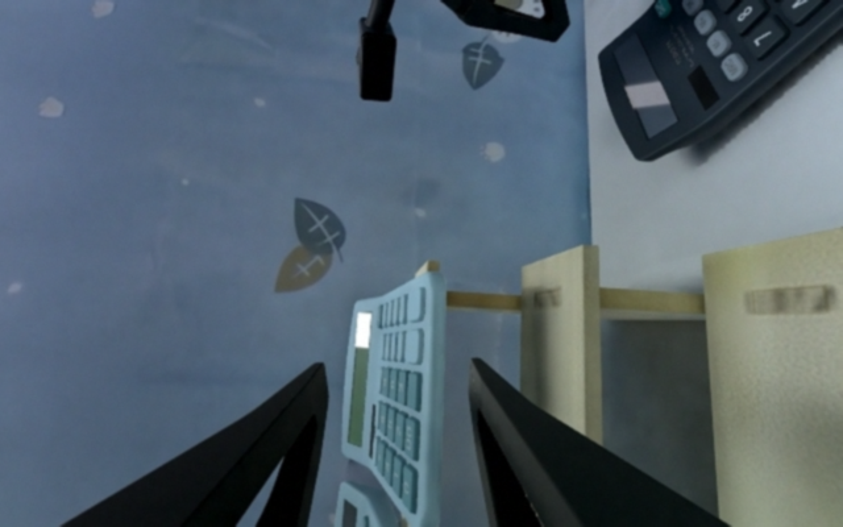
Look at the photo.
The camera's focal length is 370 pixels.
Check the wrist cam and decide if the hand goes up or down to aim at the light blue calculator at 398,443. Tell me briefly.
Should be down.
The distance from the gripper fingertips to the point at 564,390 is what, in centimetres? Roughly is fine. Tell me briefly.
Looks like 10 cm.
Tell me how the hand must move, in its own frame, to be at the point at 801,17. Answer in centimetres. Roughly is fine. Tell me briefly.
The fingertips need to go 19 cm to the right, 11 cm up and 11 cm forward.
